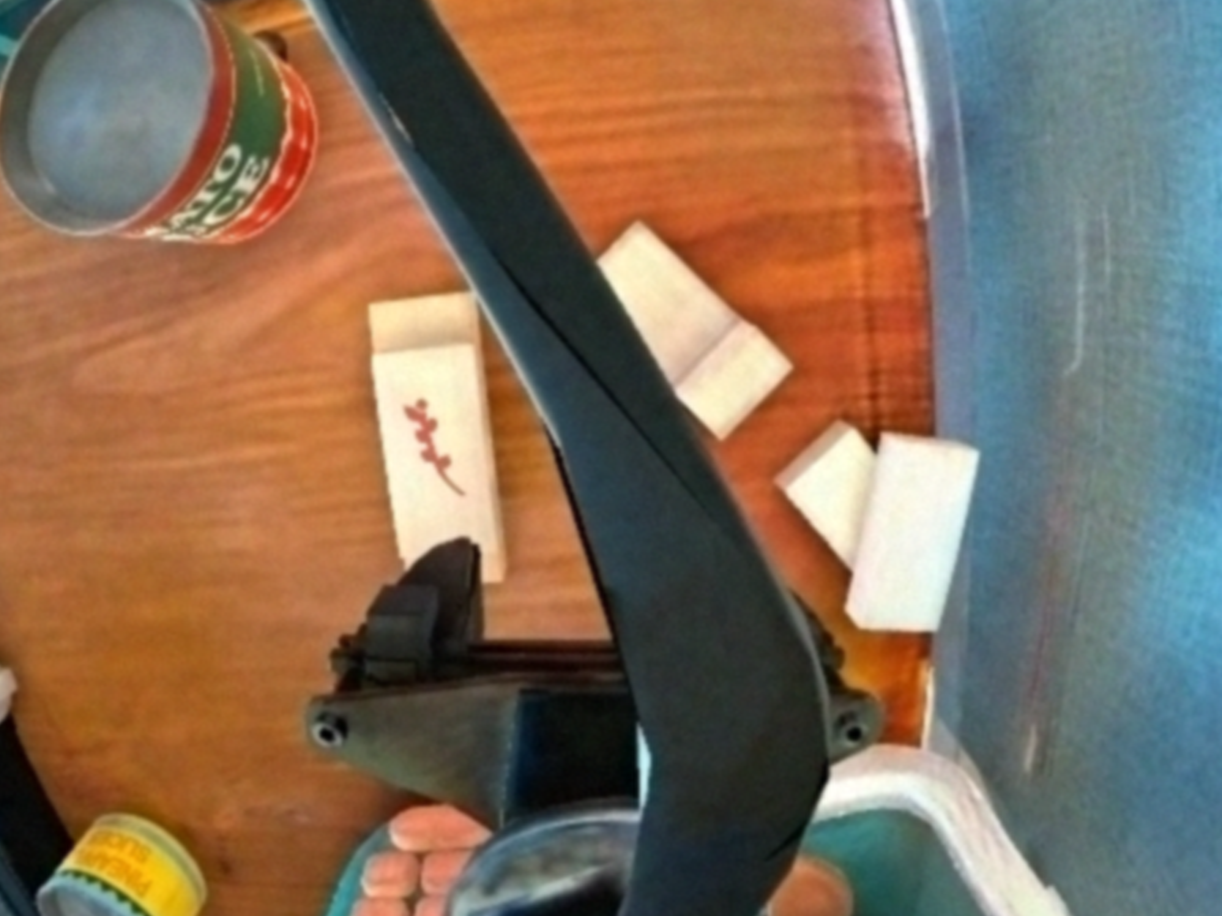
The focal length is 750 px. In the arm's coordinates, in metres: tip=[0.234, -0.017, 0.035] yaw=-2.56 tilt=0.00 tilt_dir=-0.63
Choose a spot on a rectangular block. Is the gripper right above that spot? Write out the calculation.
Rectangular block: at (881, 597)
Going straight down, the gripper lands at: (585, 516)
Offset right in the image ≈ 0.092 m
Offset up in the image ≈ -0.019 m
Image right, in the arm's axes = (cos(yaw), sin(yaw)) = (cos(-2.56), sin(-2.56)) = (-0.836, -0.549)
Image up, in the arm's axes = (-sin(yaw), cos(yaw)) = (0.549, -0.836)
Move = offset right × image right + offset up × image up = 0.092 × (-0.836, -0.549) + (-0.019) × (0.549, -0.836) = (-0.087, -0.035) m
New position = tip + move = (0.234, -0.017) + (-0.087, -0.035) = (0.147, -0.052) m
Distance to move = √((-0.087)² + (-0.035)²) = 0.094 m
Lined up (within 0.02 m)? 0.094 ≥ 0.02, so no
